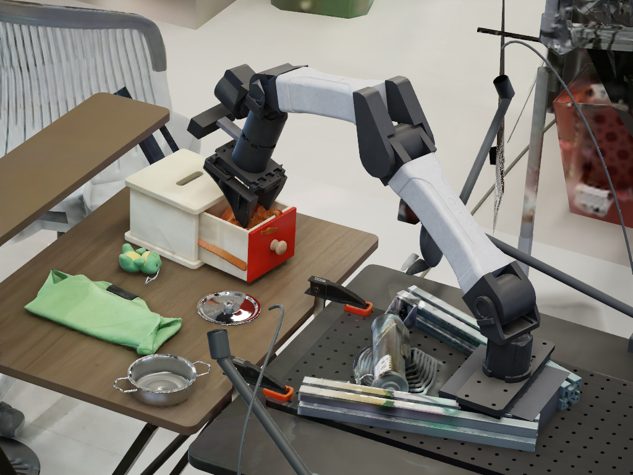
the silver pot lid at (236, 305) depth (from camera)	2.95 meters
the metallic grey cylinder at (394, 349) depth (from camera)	2.75 meters
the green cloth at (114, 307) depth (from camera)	2.90 meters
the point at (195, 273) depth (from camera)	3.04 meters
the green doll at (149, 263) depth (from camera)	3.01 meters
